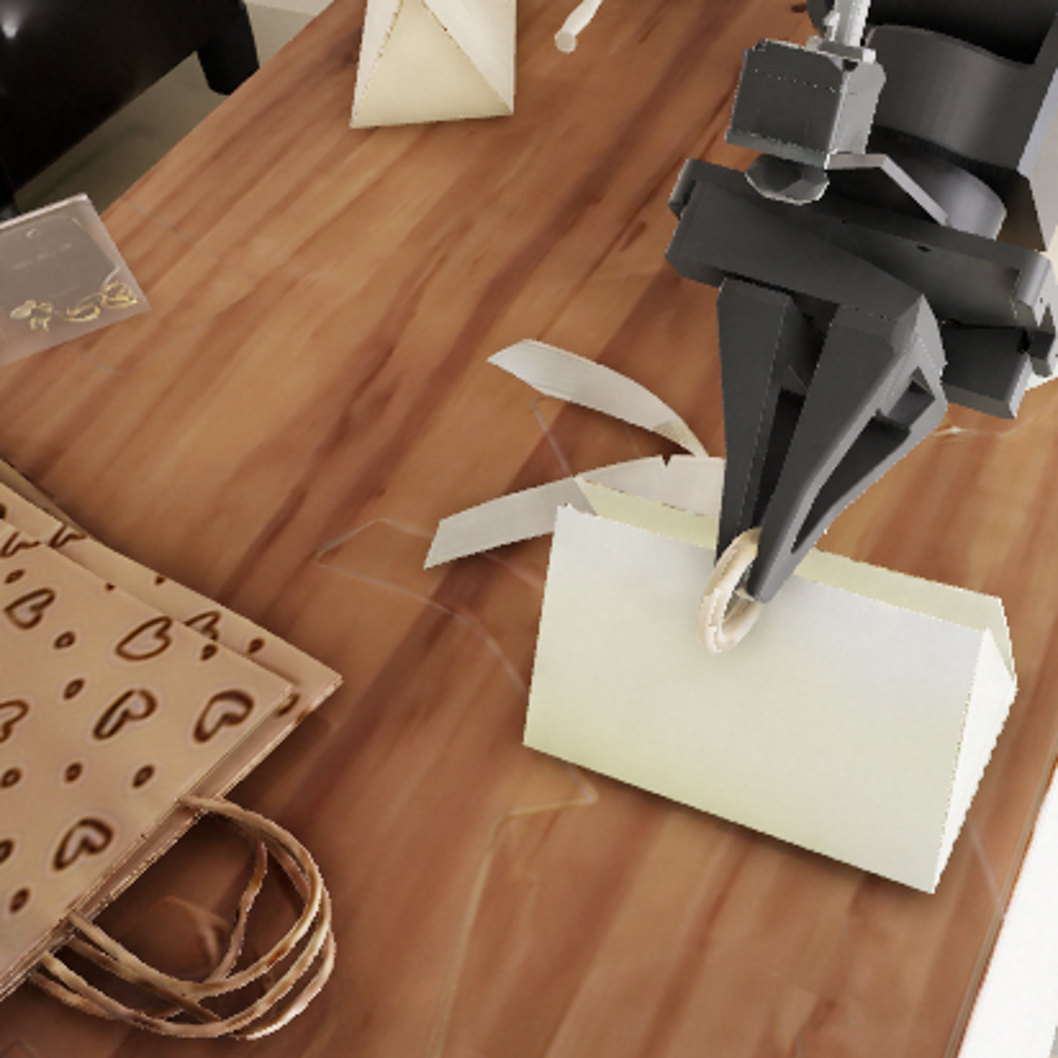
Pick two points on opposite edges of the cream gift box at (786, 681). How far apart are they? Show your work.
Actual span: about 13.4 cm
Edges: (544, 593), (990, 755)
Span in pixels = sqrt((990 - 544)^2 + (755 - 593)^2) = 475 px
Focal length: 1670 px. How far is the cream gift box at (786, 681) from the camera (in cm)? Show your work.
Depth = focal length * actual span / span in pixels = 1670 * 13.4 / 475 = 47.1 cm
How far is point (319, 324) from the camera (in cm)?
65.7
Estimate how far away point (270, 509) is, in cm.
58.6
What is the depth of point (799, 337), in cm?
44.0
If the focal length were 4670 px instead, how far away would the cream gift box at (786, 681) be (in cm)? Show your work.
Depth = focal length * actual span / span in pixels = 4670 * 13.4 / 475 = 131.7 cm
